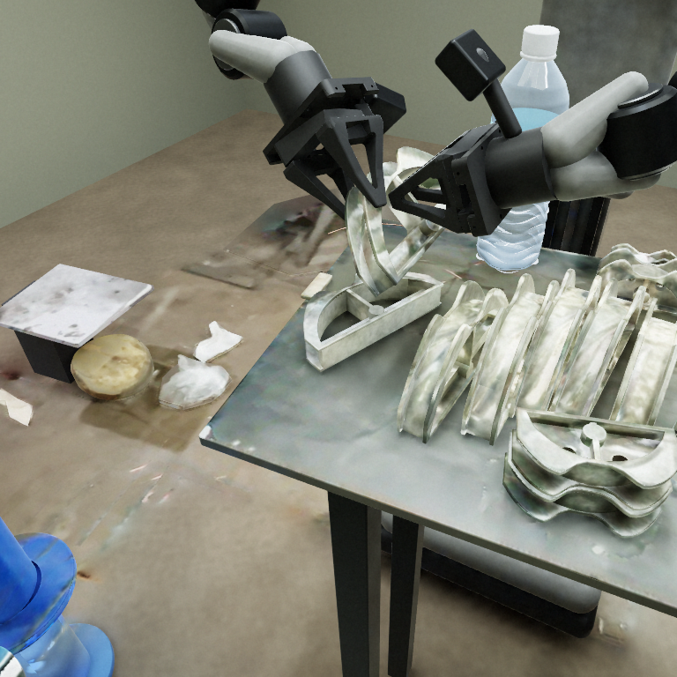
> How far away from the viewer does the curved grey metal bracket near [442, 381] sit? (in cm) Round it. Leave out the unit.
50
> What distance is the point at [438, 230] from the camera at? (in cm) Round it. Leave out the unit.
55
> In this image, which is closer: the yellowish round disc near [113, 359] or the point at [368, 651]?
point at [368, 651]
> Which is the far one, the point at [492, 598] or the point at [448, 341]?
point at [492, 598]
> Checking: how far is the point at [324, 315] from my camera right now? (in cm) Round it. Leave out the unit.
64
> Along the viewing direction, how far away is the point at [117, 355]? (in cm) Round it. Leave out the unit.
191
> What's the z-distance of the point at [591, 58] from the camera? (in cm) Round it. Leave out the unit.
76
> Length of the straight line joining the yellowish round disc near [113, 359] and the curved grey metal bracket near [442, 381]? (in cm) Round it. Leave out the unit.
161
